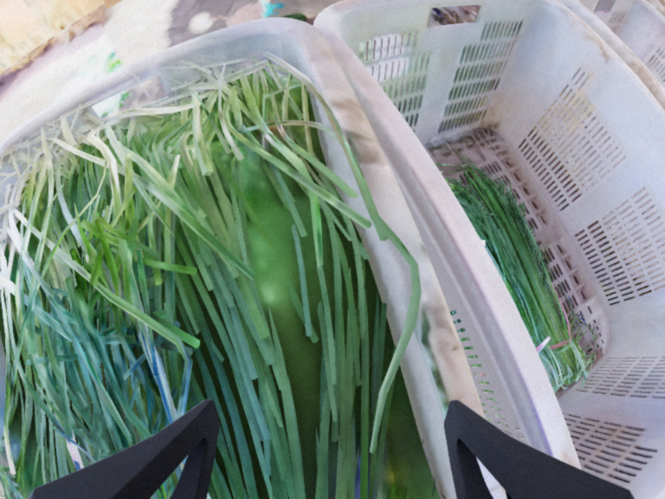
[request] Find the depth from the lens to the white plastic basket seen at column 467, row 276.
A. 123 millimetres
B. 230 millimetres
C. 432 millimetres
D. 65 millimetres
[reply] B.
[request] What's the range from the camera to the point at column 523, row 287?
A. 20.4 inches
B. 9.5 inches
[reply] A.
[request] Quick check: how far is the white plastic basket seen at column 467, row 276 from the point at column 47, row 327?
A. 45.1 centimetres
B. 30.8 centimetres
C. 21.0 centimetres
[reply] B.
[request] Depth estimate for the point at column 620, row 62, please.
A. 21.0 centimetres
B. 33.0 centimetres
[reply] B.
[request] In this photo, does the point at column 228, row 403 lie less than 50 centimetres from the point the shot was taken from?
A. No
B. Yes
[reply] B.
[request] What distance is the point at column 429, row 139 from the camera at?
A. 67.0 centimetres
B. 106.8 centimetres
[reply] A.
